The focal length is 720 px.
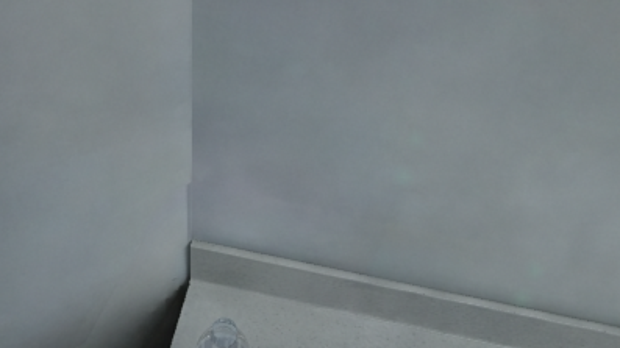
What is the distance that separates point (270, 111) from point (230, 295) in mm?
421

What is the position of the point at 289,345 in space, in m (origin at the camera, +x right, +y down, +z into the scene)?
(-0.034, 0.273, 1.151)

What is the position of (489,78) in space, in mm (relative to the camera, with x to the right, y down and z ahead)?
(191, -103, 806)

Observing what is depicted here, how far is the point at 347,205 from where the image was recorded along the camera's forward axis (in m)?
1.008

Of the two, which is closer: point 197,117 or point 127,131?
point 127,131

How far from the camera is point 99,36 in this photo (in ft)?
2.380

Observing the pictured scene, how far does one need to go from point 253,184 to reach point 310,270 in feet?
0.648

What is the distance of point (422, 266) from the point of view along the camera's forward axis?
1.093 metres

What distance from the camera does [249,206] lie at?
1.044 metres

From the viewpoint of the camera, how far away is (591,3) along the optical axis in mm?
720

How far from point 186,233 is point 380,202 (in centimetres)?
31.3

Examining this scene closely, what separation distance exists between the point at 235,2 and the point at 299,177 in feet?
0.942

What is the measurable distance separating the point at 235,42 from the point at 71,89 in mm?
190

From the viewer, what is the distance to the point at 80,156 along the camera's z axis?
2.735ft

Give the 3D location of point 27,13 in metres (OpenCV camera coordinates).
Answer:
(-0.263, -0.150, 0.650)

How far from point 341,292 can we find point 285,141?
33.8cm

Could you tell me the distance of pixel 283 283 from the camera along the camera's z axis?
1.165m

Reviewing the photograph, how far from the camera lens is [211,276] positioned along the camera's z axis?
3.887 ft

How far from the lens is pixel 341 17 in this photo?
768 millimetres
